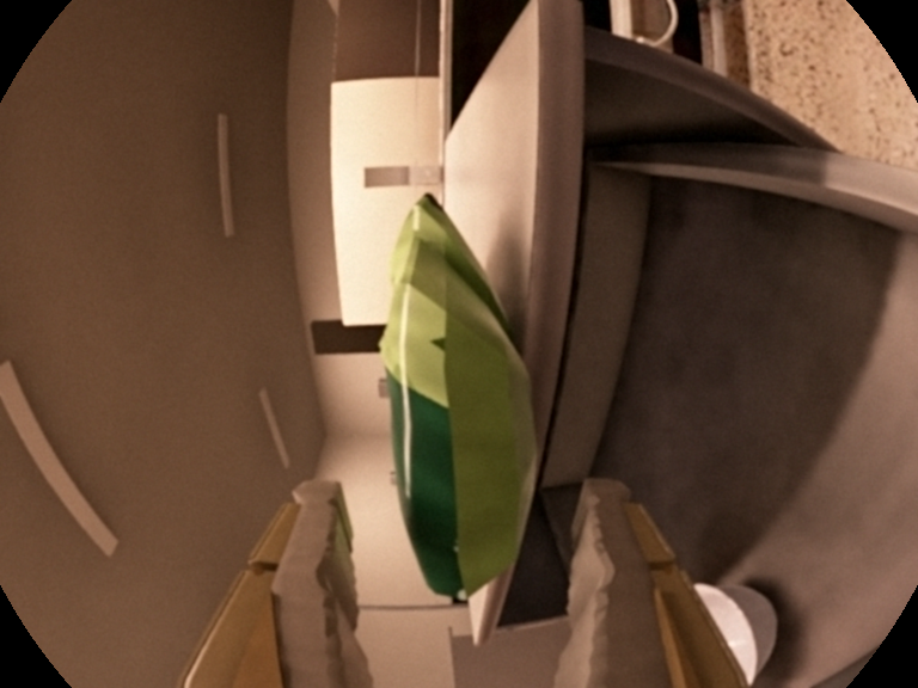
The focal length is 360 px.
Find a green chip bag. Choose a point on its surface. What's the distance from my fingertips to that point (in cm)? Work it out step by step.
Where the fingertips would meet: pixel (462, 506), depth ≈ 11.3 cm
Green chip bag: pixel (483, 441), depth ≈ 10.5 cm
Ahead = object depth − fingertip depth = 10.5 − 11.3 = -0.8 cm
Right of the fingertips ≈ 0.6 cm
Down from the fingertips ≈ -2.6 cm
Distance = √(ahead² + right² + down²) = √((-0.8)² + 0.6² + (-2.6)²) = 2.8 cm
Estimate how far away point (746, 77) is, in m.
0.534
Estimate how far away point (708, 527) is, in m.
0.265
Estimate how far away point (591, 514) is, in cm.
8.5
